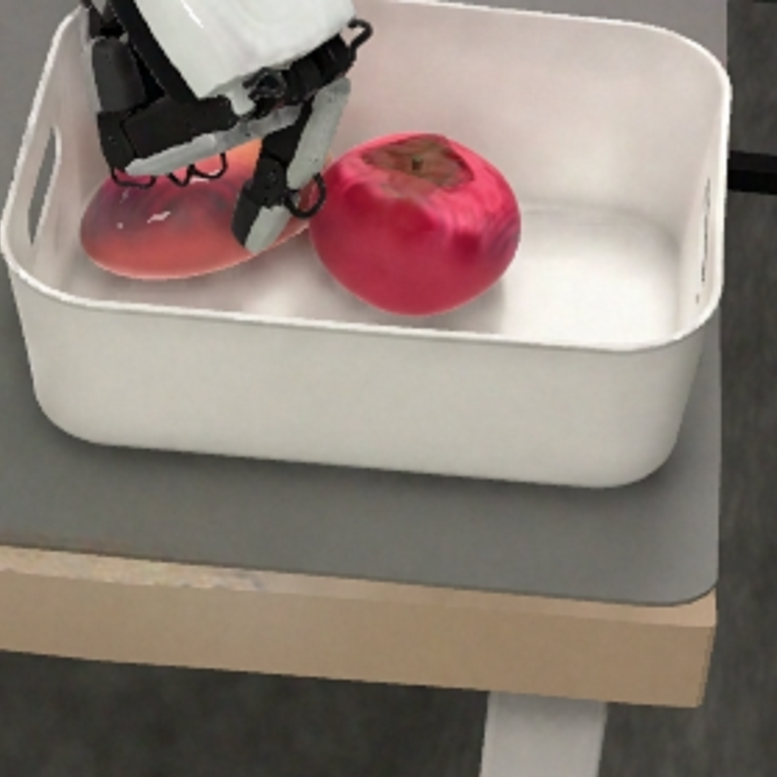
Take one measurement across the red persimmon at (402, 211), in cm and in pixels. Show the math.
Actual size ≈ 8.2 cm
Edge pixels: (344, 153), (483, 292)
Size in the image = sqrt((483 - 344)^2 + (292 - 153)^2) = 197 px
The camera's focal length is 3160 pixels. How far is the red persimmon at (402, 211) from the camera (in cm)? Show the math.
Depth = focal length * actual size / size in the image = 3160 * 8.2 / 197 = 131.5 cm
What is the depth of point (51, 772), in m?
2.185
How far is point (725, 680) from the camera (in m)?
2.263
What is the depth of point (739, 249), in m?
2.599
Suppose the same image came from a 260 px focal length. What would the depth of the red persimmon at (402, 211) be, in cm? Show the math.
Depth = focal length * actual size / size in the image = 260 * 8.2 / 197 = 10.8 cm
